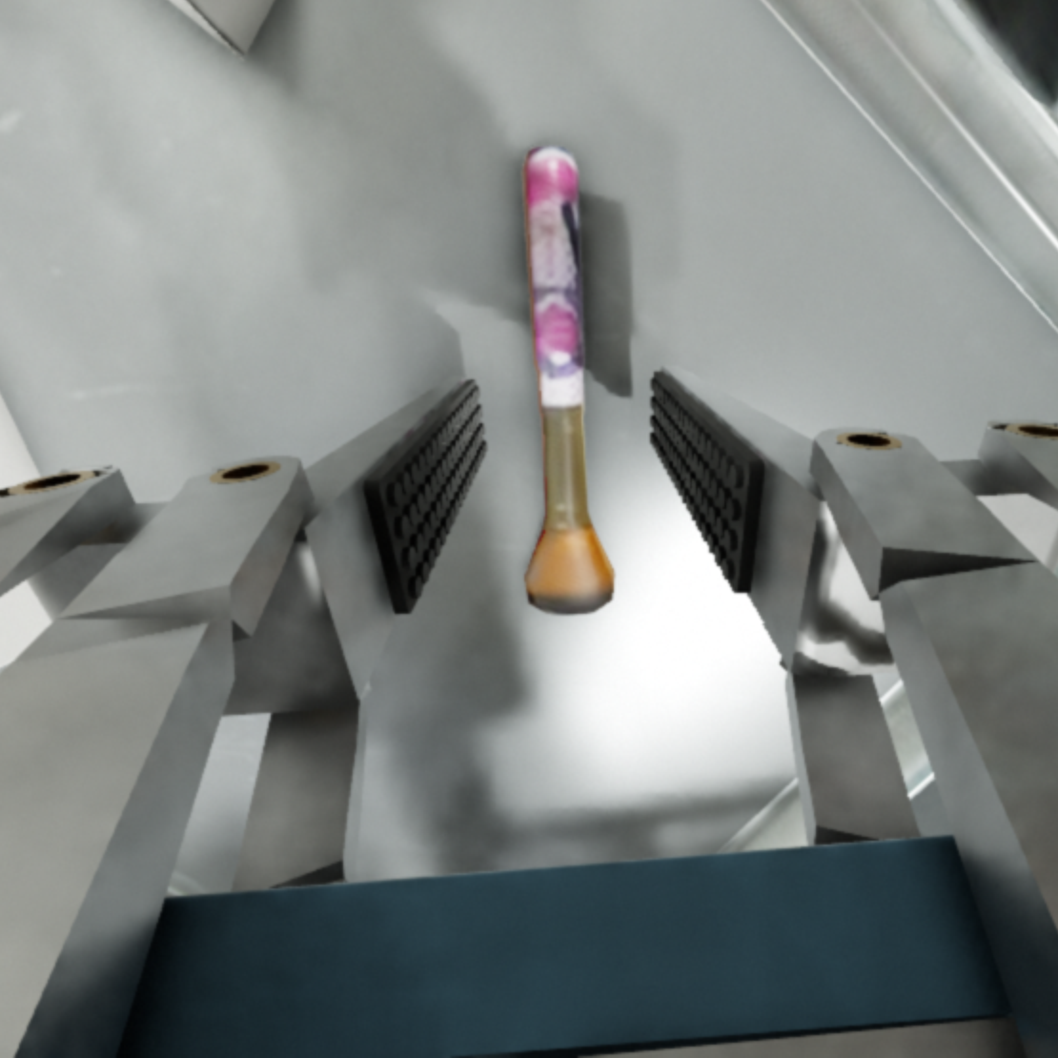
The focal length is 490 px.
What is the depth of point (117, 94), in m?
0.136
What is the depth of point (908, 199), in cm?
14.9
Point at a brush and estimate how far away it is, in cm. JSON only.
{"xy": [572, 540], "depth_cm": 16.5}
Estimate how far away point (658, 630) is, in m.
0.181
